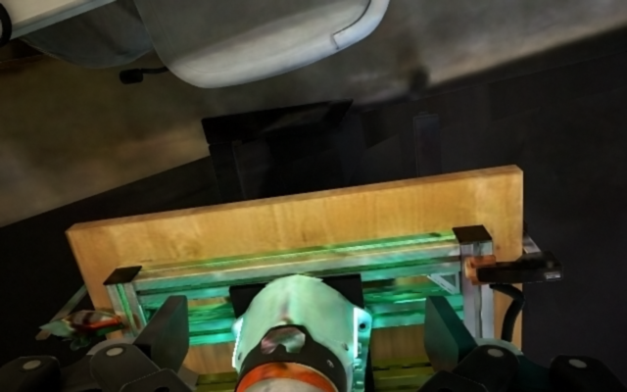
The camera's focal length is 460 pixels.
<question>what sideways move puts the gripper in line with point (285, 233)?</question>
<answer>3.5cm to the left</answer>
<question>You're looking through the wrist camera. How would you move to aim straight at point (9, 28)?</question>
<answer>27.7cm to the left, 14.4cm up</answer>
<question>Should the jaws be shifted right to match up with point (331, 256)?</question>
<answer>yes</answer>
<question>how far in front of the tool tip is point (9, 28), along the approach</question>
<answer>27.6cm</answer>
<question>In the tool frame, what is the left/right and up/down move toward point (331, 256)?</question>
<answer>2.6cm to the right, 11.5cm down</answer>
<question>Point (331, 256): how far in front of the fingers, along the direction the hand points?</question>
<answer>39.4cm</answer>
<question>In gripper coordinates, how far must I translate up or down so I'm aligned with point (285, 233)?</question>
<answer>9.5cm down</answer>
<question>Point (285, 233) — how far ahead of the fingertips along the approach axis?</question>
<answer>42.9cm</answer>
